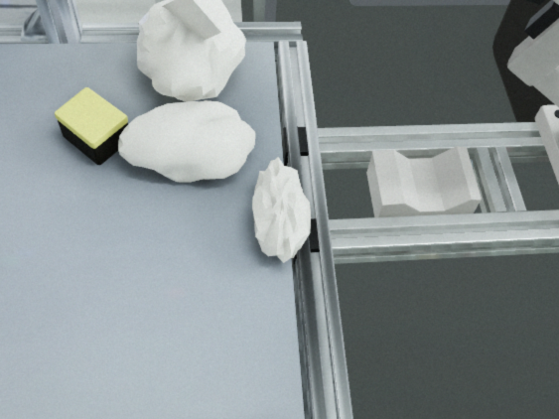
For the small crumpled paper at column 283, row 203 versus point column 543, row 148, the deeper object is point column 543, row 148.
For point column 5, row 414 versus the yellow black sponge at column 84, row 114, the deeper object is the yellow black sponge at column 84, row 114.
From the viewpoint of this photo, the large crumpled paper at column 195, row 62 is 58.5 centimetres away.
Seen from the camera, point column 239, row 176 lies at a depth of 60.2 centimetres.
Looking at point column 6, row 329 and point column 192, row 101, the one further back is point column 192, row 101.
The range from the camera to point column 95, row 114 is 58.7 centimetres.
